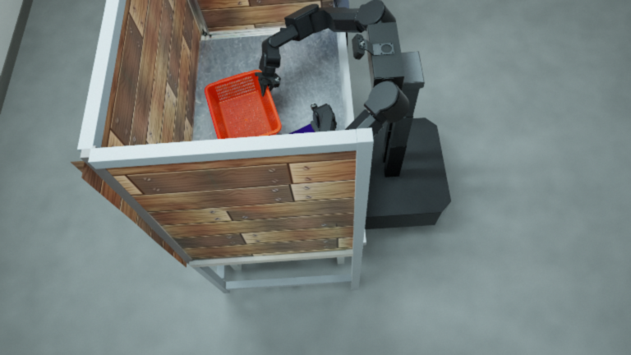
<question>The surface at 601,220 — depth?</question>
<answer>Approximately 2.68 metres.</answer>
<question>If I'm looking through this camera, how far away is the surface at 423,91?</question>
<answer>The camera is 3.13 metres from the surface at 423,91.</answer>
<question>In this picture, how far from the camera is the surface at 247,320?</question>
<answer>Depth: 2.56 metres.</answer>
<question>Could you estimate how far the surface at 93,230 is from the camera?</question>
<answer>About 2.84 metres from the camera.</answer>
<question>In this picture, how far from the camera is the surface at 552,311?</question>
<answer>Roughly 2.48 metres.</answer>
